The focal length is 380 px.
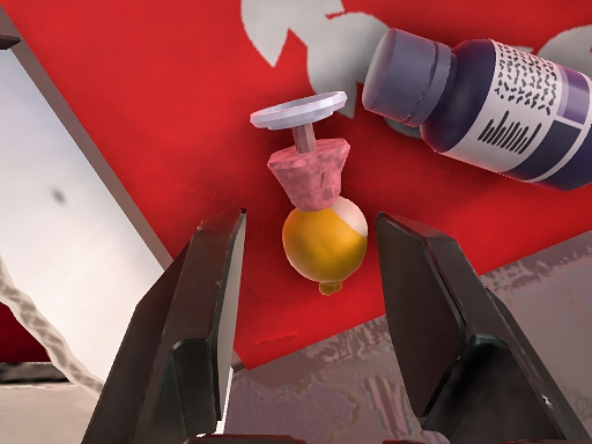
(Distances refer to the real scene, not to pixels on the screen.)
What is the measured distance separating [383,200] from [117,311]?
7.9 cm

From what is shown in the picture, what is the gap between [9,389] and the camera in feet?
0.401

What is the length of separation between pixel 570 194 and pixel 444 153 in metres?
0.053

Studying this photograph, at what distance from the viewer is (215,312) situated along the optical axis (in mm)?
61

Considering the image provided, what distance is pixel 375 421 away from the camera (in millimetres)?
108

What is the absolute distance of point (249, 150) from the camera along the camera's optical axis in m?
0.107

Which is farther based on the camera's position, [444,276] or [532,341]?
[532,341]

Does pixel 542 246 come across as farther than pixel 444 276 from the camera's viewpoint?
Yes

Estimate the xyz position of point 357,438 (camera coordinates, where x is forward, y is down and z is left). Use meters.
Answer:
(0.106, 0.061, -0.017)

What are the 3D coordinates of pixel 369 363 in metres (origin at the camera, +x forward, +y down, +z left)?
(0.121, 0.046, -0.024)

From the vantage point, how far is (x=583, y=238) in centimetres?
12.0

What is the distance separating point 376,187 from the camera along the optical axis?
0.367ft

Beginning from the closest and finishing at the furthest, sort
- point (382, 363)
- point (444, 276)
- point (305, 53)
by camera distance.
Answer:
1. point (444, 276)
2. point (305, 53)
3. point (382, 363)

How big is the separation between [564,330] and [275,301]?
85mm

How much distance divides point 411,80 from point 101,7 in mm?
77

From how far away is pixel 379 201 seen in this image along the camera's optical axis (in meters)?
0.114

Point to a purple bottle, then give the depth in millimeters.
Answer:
(519,127), 81 millimeters

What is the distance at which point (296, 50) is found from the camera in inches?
3.84
